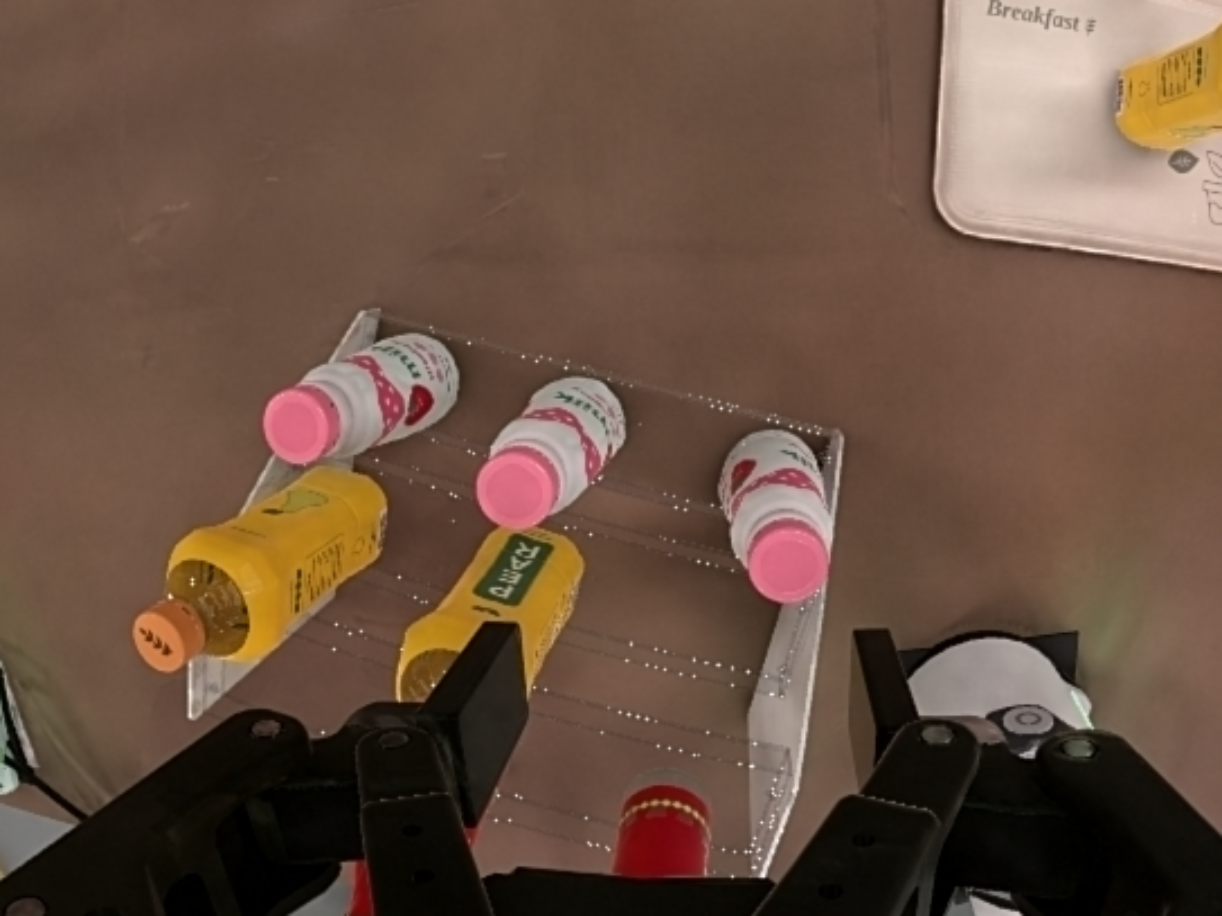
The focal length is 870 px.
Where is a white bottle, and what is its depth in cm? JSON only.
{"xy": [381, 388], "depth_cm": 47.8}
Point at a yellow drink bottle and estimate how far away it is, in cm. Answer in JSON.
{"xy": [1164, 104], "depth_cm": 50.1}
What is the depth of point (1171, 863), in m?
0.074
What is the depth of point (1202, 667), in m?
0.632
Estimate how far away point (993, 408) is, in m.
0.609
